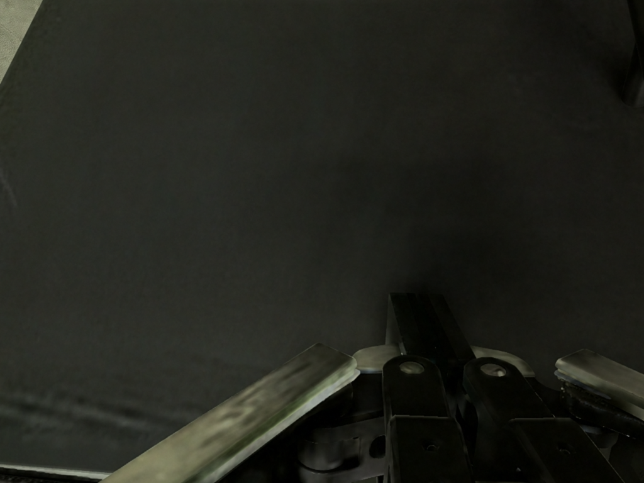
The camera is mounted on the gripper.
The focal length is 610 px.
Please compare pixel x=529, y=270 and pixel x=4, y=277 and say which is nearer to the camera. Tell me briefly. Depth-wise, of pixel x=529, y=270 and pixel x=4, y=277, the nearer is pixel x=529, y=270.
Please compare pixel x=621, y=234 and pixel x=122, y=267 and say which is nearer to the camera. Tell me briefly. Depth-wise, of pixel x=621, y=234 and pixel x=122, y=267, the nearer is pixel x=621, y=234.
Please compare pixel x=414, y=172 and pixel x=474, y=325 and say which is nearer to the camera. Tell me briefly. Depth-wise, of pixel x=414, y=172 and pixel x=474, y=325, the nearer is pixel x=474, y=325.
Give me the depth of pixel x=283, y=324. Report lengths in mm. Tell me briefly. In this image, the depth of pixel x=283, y=324 is roughly 190 millimetres.
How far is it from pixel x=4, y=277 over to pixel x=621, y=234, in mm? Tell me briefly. The segment joining pixel x=4, y=277 and pixel x=621, y=234 has a length of 212 millimetres.
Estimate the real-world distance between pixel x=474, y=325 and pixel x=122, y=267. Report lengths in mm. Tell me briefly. Pixel x=474, y=325 and pixel x=122, y=267 are 122 millimetres apart.
